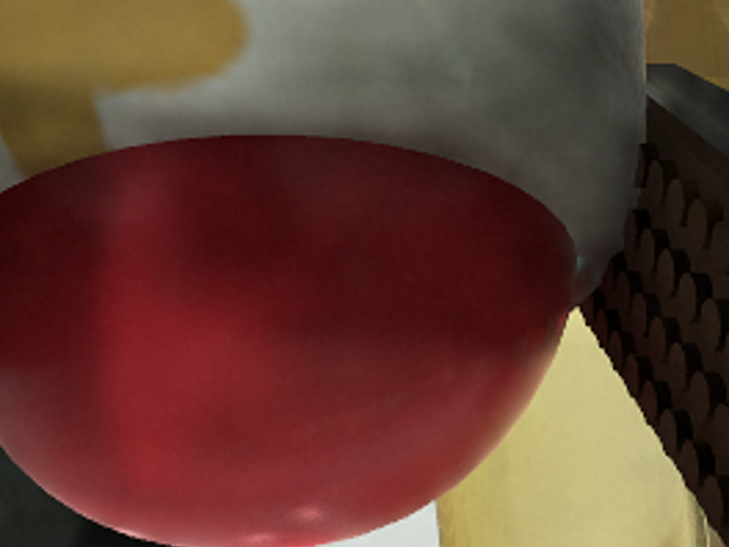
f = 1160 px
1. Give me the range from the camera to the spot at [468, 211].
7.5 centimetres
2. Please determine how far apart the spot at [1, 203] and the spot at [537, 45] are.
3.6 centimetres
3. How far back from the lens is the spot at [619, 225]?
8.5 centimetres
4. How far is the spot at [233, 67] from where the picture was taken?
6.8 centimetres
5. Is the camera more than 10 centimetres away from the spot at [144, 37]?
no
6. need distance the spot at [468, 211] to the spot at [233, 67]
1.8 centimetres
